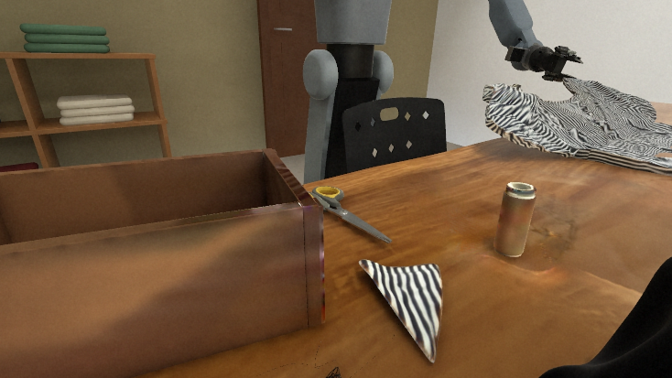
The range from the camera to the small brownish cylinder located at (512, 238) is 27 centimetres.
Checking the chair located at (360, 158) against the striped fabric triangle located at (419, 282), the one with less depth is the striped fabric triangle.
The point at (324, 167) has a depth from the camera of 113 centimetres.
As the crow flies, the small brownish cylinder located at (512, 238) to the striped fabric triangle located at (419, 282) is 9 centimetres.
